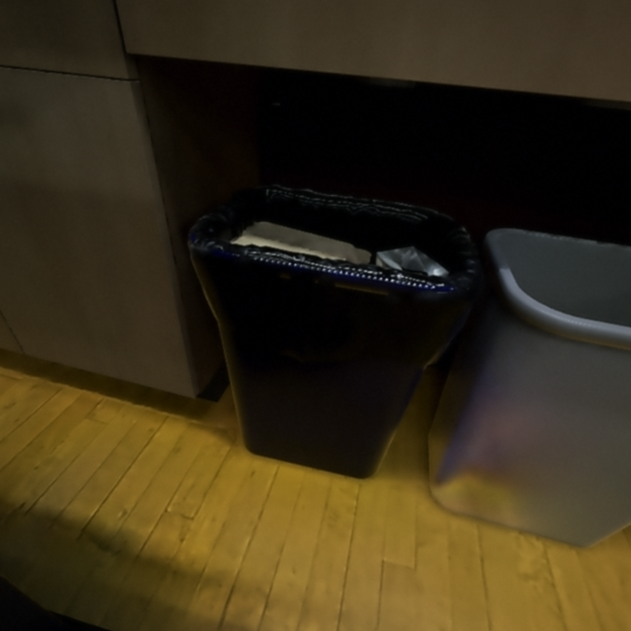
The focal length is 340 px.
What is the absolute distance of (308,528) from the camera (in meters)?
0.639

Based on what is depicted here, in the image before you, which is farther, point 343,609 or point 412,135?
point 412,135

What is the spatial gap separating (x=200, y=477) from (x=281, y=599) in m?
0.267

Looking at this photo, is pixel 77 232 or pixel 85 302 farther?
pixel 85 302

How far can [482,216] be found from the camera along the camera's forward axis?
0.745 metres

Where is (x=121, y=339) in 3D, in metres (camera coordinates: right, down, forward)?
(-0.383, 0.046, 0.681)

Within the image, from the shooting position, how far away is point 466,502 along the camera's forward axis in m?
0.640

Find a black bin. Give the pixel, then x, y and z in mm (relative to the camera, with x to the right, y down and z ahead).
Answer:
[310,326], at (-7, 14, 465)

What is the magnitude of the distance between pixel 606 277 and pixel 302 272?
529mm

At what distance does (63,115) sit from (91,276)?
10.07 inches

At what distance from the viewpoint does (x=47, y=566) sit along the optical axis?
0.569 meters

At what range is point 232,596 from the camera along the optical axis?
552mm

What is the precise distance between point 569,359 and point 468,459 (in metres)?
0.260

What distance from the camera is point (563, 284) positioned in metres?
0.591

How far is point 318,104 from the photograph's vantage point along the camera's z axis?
2.852 ft

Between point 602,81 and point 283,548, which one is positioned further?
point 283,548

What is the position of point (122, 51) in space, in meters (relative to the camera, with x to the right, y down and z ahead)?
(-0.217, -0.297, 0.384)

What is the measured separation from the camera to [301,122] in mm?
731
